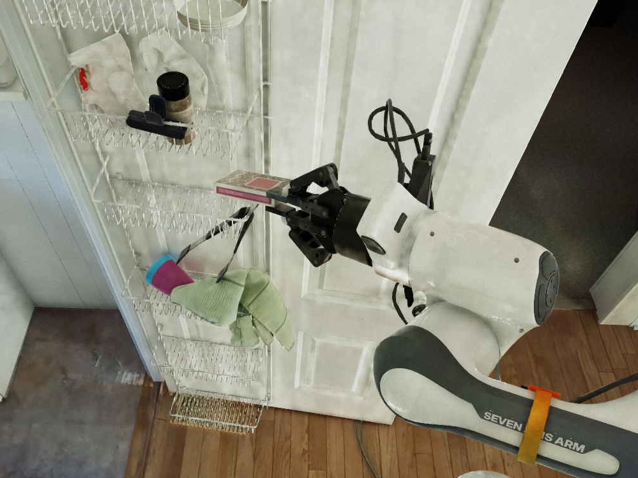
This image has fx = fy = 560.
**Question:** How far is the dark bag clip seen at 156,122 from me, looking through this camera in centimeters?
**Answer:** 77.0 centimeters

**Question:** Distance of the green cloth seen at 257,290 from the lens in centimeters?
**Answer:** 116.6 centimeters

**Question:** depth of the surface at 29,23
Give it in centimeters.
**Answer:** 88.6 centimeters

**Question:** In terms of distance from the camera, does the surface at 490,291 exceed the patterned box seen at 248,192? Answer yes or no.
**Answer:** no

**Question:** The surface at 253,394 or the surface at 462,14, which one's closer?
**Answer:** the surface at 462,14

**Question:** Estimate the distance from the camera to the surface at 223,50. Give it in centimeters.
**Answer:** 78.6 centimeters

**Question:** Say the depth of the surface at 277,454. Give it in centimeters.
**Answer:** 180.6 centimeters

